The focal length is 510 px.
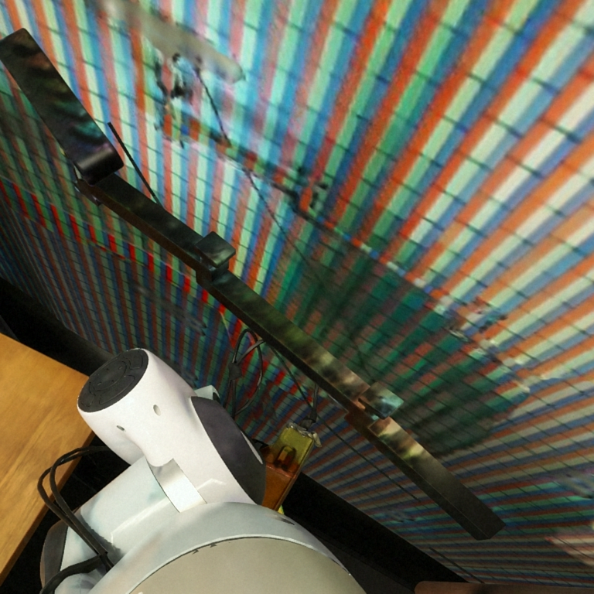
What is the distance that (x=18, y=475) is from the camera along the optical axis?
2.068ft

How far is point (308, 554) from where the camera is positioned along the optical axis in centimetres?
17.5

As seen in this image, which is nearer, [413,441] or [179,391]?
[179,391]

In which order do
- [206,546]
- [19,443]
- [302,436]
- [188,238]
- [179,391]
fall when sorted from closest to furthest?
[206,546], [179,391], [188,238], [302,436], [19,443]

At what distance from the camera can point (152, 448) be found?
395 millimetres

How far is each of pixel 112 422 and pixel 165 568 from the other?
0.26m

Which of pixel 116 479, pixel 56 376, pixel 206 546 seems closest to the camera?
pixel 206 546

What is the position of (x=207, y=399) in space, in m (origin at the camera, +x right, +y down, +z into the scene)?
(-0.079, 0.090, 0.453)

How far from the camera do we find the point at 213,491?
0.38 meters

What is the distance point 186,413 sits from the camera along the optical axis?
418mm

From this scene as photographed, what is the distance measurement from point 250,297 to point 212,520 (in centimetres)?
32.5

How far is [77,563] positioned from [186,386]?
17.0cm

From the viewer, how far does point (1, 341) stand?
694 millimetres

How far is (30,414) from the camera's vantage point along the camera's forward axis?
26.11 inches

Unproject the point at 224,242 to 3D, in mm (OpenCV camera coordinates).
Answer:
(-67, -51, 477)

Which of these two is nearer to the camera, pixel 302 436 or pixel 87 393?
pixel 87 393

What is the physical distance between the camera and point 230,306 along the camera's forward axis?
1.677ft

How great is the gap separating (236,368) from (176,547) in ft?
1.20

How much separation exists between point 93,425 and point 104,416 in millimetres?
19

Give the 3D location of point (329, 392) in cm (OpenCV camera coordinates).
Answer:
(3.1, 9.3, 50.2)

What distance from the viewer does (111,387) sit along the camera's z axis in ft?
1.36

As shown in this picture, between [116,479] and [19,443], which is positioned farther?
[19,443]

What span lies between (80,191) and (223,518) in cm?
45.9
